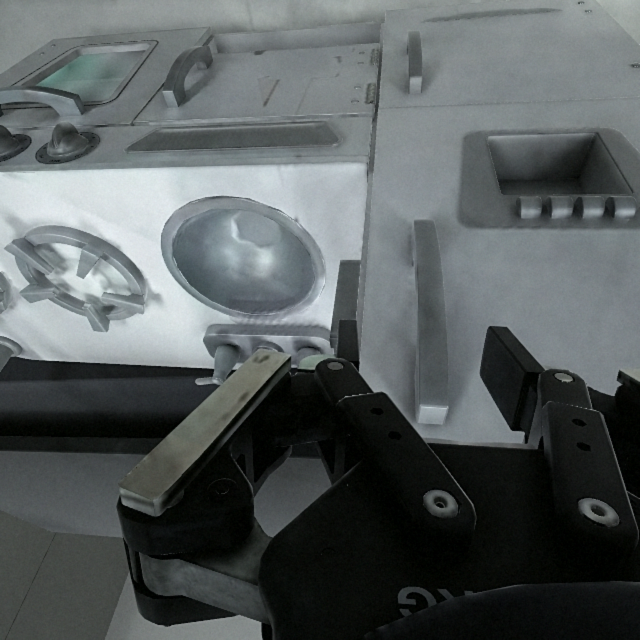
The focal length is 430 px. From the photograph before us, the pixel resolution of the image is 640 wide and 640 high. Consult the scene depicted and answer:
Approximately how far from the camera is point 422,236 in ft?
0.771

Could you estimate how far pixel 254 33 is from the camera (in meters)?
0.611

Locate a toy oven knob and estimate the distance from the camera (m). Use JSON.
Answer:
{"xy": [61, 142], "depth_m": 0.398}

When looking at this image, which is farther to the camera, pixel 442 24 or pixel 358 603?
pixel 442 24

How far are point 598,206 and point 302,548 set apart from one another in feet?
0.921

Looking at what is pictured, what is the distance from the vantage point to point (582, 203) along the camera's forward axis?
0.266 m

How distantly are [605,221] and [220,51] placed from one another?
0.594 metres

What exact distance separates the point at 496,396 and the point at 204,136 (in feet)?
1.169

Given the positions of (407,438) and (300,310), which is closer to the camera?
(407,438)

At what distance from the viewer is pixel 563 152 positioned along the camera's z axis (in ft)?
1.134

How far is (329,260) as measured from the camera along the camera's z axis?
1.381 ft

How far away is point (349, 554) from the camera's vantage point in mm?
70

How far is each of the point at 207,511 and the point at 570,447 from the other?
0.071m

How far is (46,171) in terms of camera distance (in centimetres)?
37.6

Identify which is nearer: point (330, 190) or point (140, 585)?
point (140, 585)

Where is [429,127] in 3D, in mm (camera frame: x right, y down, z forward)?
(92, -161, 361)

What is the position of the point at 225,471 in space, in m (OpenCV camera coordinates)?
(-0.018, 0.029, 0.084)

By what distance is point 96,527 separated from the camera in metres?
1.025
